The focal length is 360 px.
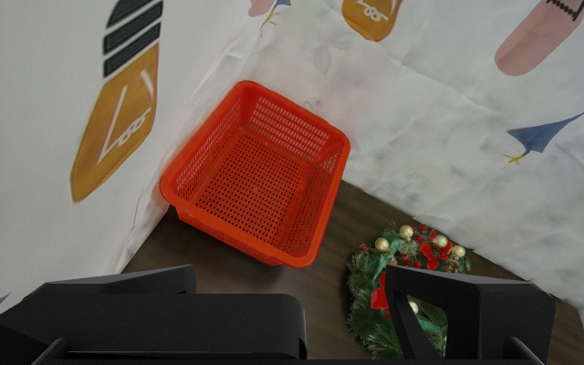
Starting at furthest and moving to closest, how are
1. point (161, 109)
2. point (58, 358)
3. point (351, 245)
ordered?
point (351, 245) → point (161, 109) → point (58, 358)

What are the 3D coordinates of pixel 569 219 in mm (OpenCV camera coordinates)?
(544, 72, 700)

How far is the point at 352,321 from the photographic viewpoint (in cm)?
61.1

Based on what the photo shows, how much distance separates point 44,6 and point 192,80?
21.6cm

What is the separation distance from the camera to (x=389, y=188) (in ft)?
2.657

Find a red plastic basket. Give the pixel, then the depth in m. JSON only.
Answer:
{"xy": [274, 255], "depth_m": 0.511}

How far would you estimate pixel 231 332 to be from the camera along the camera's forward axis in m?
0.075

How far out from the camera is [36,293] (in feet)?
0.291

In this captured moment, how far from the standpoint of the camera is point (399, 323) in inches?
5.80

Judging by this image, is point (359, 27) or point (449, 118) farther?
point (449, 118)

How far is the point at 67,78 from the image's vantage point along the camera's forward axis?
0.167 meters

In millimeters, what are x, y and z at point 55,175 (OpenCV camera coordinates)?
(-136, -4, 205)

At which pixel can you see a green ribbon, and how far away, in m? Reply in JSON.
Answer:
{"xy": [383, 261], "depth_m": 0.645}

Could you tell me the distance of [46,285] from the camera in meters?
0.093

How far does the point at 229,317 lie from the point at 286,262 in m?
0.440

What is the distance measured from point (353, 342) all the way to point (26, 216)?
544 mm

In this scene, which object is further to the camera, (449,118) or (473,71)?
(449,118)

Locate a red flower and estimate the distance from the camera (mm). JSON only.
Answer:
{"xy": [432, 265], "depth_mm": 681}

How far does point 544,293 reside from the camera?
0.090 meters

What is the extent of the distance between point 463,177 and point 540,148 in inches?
5.50
